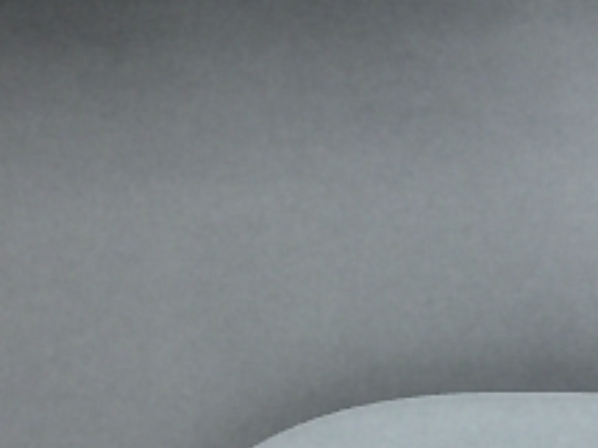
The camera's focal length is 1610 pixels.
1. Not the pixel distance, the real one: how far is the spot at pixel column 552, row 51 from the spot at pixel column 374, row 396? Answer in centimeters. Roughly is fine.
Approximately 6 centimetres.
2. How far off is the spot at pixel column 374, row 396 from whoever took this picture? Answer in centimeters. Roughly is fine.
Approximately 23 centimetres.
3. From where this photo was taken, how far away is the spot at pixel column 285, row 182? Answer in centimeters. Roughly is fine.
Approximately 23 centimetres.
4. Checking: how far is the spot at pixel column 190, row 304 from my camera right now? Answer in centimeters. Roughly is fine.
Approximately 23 centimetres.
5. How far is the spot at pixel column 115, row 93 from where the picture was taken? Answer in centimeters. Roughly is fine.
Approximately 23 centimetres.
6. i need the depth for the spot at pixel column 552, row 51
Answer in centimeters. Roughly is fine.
Approximately 22 centimetres.
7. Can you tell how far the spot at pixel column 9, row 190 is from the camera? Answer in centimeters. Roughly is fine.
Approximately 24 centimetres.
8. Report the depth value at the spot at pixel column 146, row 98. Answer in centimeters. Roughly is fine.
Approximately 23 centimetres.
